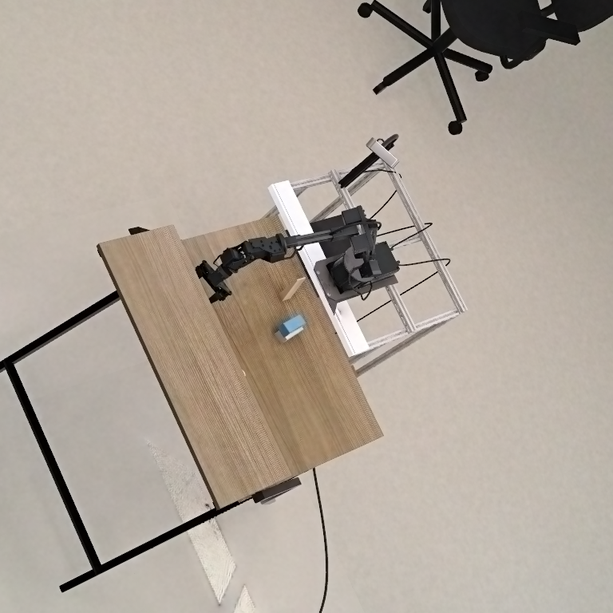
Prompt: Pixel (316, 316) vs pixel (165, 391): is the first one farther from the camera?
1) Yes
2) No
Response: 1

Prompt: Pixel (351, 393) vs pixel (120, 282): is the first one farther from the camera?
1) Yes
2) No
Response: 1

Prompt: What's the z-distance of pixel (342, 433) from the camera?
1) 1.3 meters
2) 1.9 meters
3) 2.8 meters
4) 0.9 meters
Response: 3

